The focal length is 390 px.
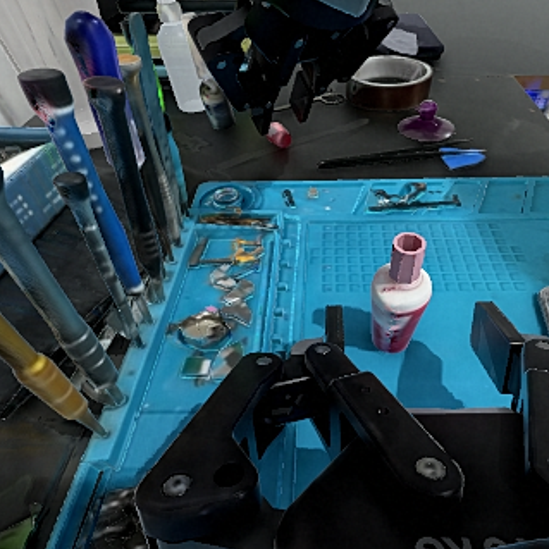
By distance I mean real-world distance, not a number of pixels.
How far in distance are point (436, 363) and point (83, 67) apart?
188 millimetres

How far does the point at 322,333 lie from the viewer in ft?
0.67

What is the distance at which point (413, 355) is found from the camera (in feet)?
0.60

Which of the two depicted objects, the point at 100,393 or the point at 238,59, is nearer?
the point at 100,393

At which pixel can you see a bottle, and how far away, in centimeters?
(388, 288), 15.7 centimeters

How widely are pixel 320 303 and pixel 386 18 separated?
0.633 feet

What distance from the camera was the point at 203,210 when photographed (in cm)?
28.1

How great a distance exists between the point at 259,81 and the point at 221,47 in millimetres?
59

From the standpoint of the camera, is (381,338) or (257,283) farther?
(257,283)

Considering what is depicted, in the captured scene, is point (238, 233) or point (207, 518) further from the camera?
point (238, 233)

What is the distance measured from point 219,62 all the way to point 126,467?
0.21 metres

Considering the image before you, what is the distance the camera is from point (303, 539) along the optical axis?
0.210 ft

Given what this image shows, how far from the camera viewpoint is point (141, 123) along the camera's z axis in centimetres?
20.1

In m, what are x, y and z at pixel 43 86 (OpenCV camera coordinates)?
(-0.066, -0.054, 0.134)

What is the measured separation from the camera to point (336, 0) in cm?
14.3

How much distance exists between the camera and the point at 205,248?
0.867 feet

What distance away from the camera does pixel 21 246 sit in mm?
121

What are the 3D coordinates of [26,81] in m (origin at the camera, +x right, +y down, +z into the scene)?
(-0.070, -0.054, 0.133)
